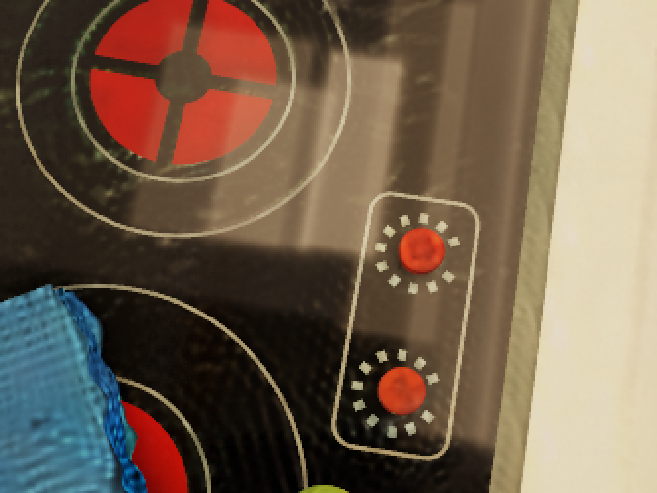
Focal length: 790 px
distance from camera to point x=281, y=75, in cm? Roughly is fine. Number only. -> 22
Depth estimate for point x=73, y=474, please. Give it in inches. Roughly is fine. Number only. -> 7
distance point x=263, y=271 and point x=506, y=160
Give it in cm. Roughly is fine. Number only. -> 7
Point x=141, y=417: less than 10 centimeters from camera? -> No.
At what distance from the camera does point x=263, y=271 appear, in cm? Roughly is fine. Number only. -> 20
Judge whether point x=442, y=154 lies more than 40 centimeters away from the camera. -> No.
